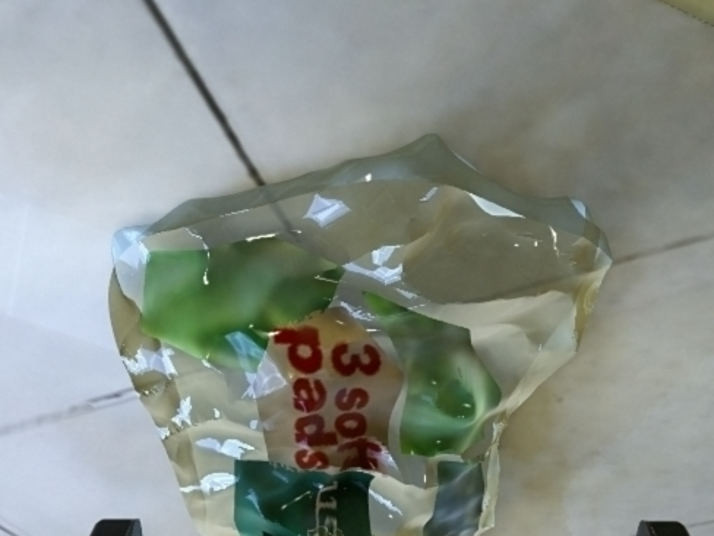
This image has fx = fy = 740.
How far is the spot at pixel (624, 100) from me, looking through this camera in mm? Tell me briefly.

108 mm from the camera.

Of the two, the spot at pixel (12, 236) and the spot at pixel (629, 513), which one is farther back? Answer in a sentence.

The spot at pixel (629, 513) is deeper.

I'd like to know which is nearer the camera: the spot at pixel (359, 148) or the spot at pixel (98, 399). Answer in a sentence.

That would be the spot at pixel (359, 148).

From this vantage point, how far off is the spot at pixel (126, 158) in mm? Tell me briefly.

112 mm from the camera.

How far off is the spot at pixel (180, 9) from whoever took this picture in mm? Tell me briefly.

Close to 97 mm.

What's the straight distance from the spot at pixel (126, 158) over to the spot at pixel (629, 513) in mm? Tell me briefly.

Looks like 156 mm.

